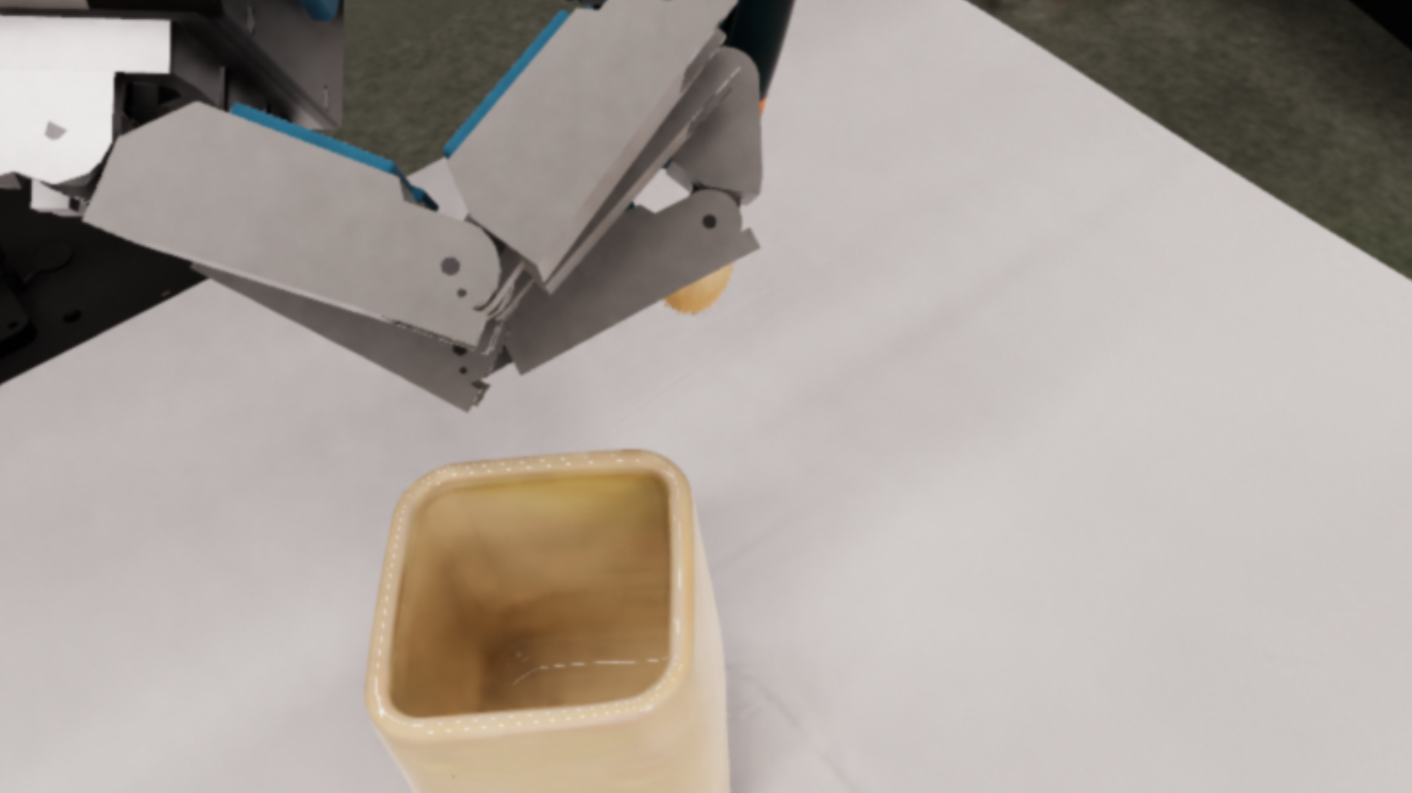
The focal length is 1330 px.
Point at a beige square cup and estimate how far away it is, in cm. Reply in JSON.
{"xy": [577, 607], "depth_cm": 43.0}
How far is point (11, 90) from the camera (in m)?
0.200
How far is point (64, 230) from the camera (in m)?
1.039
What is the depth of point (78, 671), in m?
0.452
